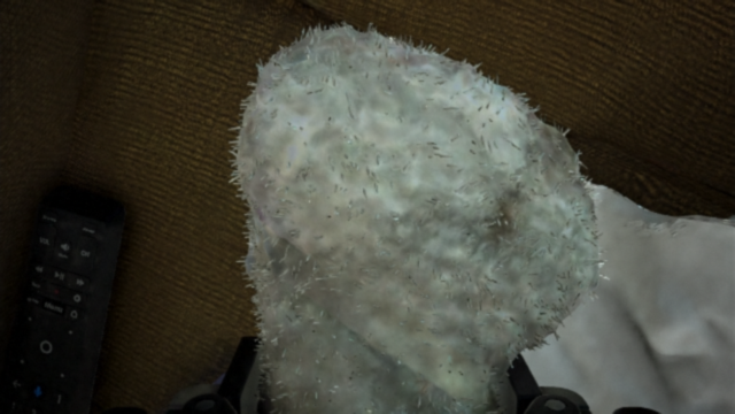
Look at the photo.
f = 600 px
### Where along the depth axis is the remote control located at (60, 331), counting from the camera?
0.331 m

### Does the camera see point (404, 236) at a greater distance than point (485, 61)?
no

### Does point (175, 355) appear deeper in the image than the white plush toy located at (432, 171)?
yes

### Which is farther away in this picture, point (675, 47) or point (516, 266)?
point (675, 47)

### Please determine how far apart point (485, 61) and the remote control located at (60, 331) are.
0.275 m

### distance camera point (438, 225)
0.148 m

